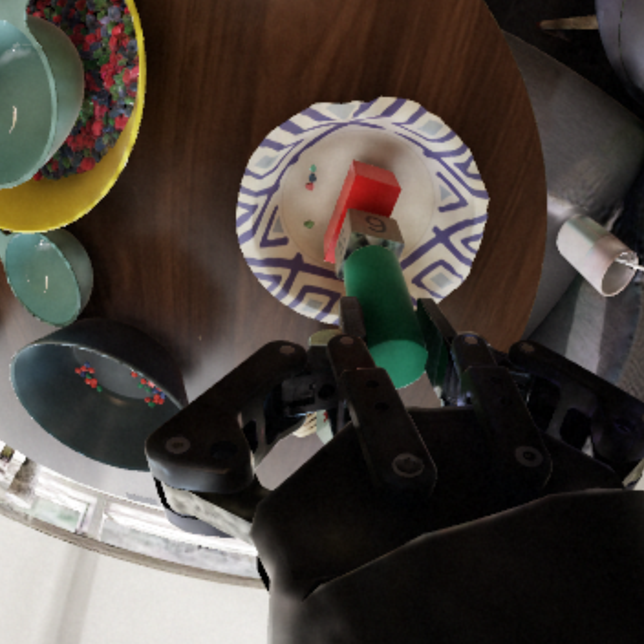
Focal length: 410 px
Please determine how far apart the teal measuring cup @ (26,101) and the dark blue bowl @ (107,427) are. In m, please.
Answer:
0.311 m.
Camera-to-pixel (580,253) range? In m, please.
Answer:
0.926 m.
Judging by depth only, is pixel (42,99) nearer to the viewer than the dark blue bowl @ (107,427)?
Answer:
Yes.
Measure the straight-line distance from pixel (580,253) to pixel (41,357). In m, please.
Answer:
1.134 m.
Which is nearer in depth, the teal measuring cup @ (26,101) or pixel (368,381)?
Answer:
Pixel (368,381).
distance camera pixel (8,152)
In m, please.
Answer:
0.172 m.
Could you work out the distance between pixel (81,467) and pixel (368,381)? In m, please.
Answer:
0.577 m.
closer to camera: pixel (103,379) or pixel (81,467)?
Answer:
Pixel (103,379).
